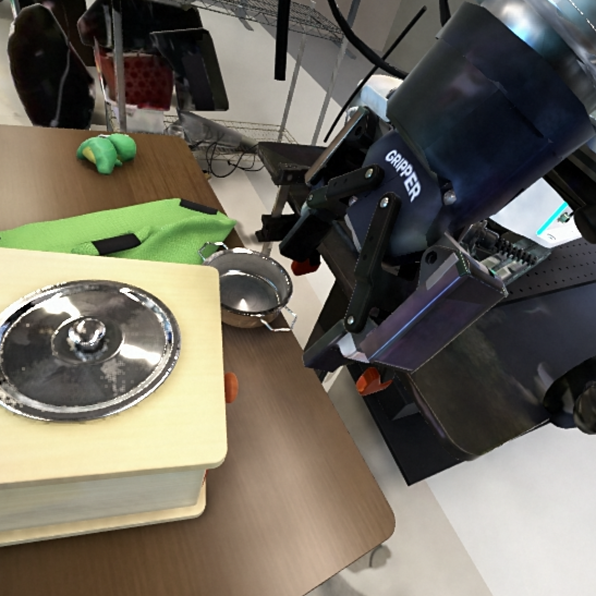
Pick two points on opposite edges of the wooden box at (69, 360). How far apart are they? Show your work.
Actual size ≈ 18.0 cm
Edges: (69, 253), (69, 536)
Size in the image = 536 - 253 = 283 px
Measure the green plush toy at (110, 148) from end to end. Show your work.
Actual size ≈ 6.2 cm
Edges: (91, 161), (129, 137)
Size in the image = sqrt((129 - 91)^2 + (161 - 137)^2) = 45 px
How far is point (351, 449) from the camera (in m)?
0.34
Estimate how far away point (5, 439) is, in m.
0.17
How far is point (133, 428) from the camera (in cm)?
19.1
